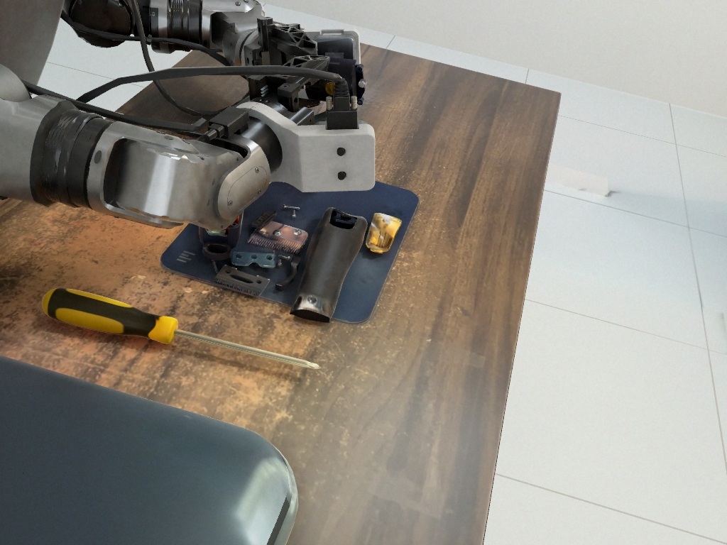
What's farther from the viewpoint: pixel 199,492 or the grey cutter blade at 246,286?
The grey cutter blade at 246,286 is farther.
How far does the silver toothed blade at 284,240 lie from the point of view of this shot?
It's about 681 mm away.
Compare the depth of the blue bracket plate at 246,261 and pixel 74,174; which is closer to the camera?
Pixel 74,174 is in front.
